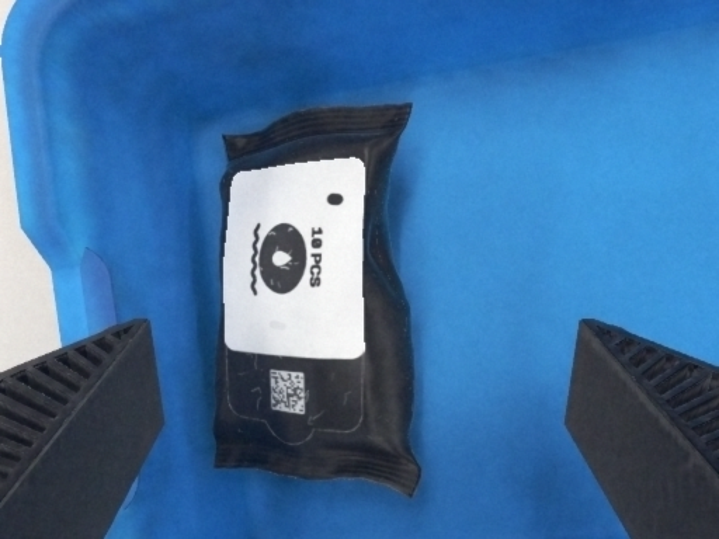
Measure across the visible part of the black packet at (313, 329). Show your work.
Actual span: about 13.1 cm
Edges: (308, 108), (318, 481)
Span in the image = sqrt((318 - 308)^2 + (481 - 108)^2) = 373 px
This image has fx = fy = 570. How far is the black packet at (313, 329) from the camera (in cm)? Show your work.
Distance from the camera = focal length * actual span / span in the image = 570 * 13.1 / 373 = 20.0 cm
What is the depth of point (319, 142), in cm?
19.0
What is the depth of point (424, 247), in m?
0.226
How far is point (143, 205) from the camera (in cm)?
19.4
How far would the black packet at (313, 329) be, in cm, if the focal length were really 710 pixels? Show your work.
Distance from the camera = focal length * actual span / span in the image = 710 * 13.1 / 373 = 24.9 cm
